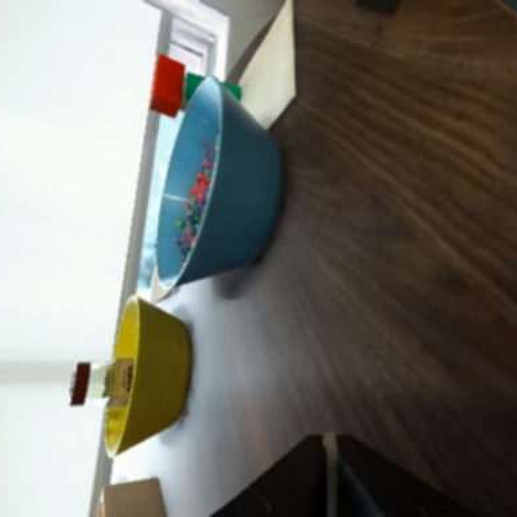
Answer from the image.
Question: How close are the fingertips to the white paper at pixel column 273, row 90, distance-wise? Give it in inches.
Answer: The fingertips are 12.7 in from the white paper at pixel column 273, row 90.

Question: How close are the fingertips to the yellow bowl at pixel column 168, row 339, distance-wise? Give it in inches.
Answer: The fingertips are 13.5 in from the yellow bowl at pixel column 168, row 339.

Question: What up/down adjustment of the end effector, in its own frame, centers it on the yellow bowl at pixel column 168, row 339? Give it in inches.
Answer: For the arm to point straight at the yellow bowl at pixel column 168, row 339, its up/down shift in the end effector's frame is 1.1 in down.

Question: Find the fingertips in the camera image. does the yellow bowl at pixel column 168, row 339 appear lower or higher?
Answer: The yellow bowl at pixel column 168, row 339 is higher in the camera image.

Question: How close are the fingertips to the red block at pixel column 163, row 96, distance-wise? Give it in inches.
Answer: The fingertips are 16.6 in from the red block at pixel column 163, row 96.

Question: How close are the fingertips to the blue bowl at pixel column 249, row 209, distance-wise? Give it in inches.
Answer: The fingertips are 7.7 in from the blue bowl at pixel column 249, row 209.

